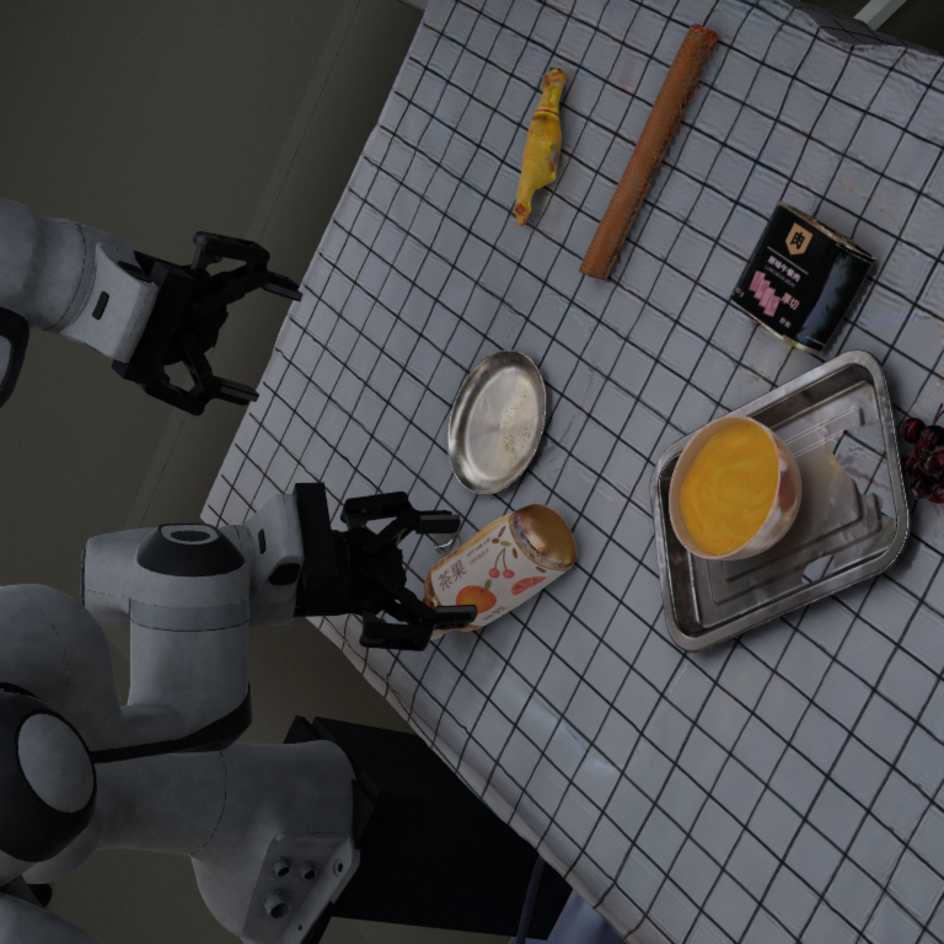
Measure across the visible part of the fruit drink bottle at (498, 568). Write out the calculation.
True span ≈ 7.5 cm
Edges: (474, 535), (523, 602)
Span in pixels = √((523 − 474)² + (602 − 535)²) = 83 px
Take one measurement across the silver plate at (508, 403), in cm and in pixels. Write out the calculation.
True span ≈ 13.8 cm
Edges: (479, 493), (514, 350)
Span in pixels = √((514 − 479)² + (493 − 350)²) = 147 px
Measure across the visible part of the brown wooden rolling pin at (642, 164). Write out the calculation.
True span ≈ 23.8 cm
Edges: (591, 276), (705, 28)
Span in pixels = √((705 − 591)² + (276 − 28)²) = 273 px
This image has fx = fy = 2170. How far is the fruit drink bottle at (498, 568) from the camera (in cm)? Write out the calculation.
Depth = focal length × true span ÷ span in pixels = 2170 × 7.5 ÷ 83 = 196.1 cm
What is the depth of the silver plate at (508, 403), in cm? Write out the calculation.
Depth = focal length × true span ÷ span in pixels = 2170 × 13.8 ÷ 147 = 203.7 cm
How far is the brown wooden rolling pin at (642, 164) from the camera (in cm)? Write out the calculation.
Depth = focal length × true span ÷ span in pixels = 2170 × 23.8 ÷ 273 = 189.2 cm
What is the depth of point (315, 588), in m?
1.82
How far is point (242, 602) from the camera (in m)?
1.75
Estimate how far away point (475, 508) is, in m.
2.03
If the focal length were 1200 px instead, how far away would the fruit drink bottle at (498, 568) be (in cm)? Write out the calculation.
Depth = focal length × true span ÷ span in pixels = 1200 × 7.5 ÷ 83 = 108.4 cm
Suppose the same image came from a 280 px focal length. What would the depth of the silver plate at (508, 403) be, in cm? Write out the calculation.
Depth = focal length × true span ÷ span in pixels = 280 × 13.8 ÷ 147 = 26.3 cm
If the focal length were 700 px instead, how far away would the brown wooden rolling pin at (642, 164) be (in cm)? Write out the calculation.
Depth = focal length × true span ÷ span in pixels = 700 × 23.8 ÷ 273 = 61.0 cm
